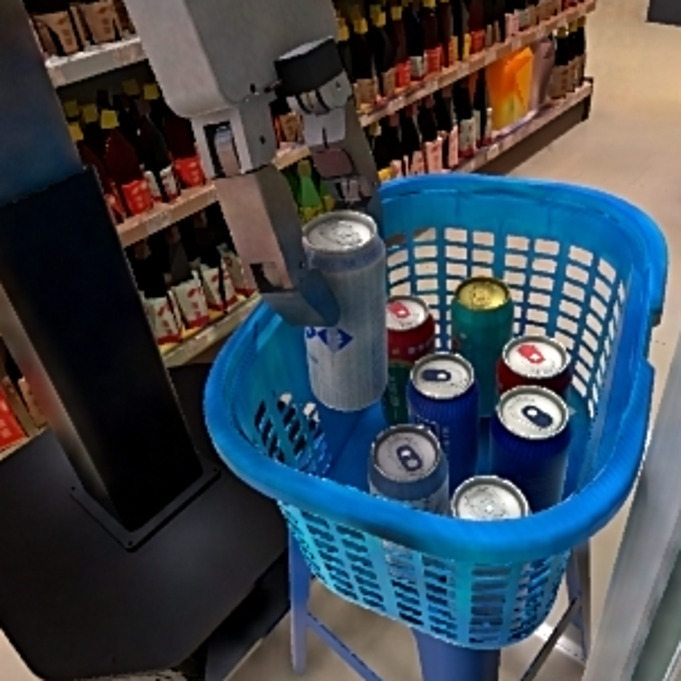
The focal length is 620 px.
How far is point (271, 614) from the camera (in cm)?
90.5
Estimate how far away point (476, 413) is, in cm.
56.0
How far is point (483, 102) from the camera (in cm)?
203.3
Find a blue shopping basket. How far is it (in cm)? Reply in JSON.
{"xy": [623, 409], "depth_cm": 40.4}
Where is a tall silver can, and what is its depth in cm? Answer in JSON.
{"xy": [361, 328], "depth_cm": 45.7}
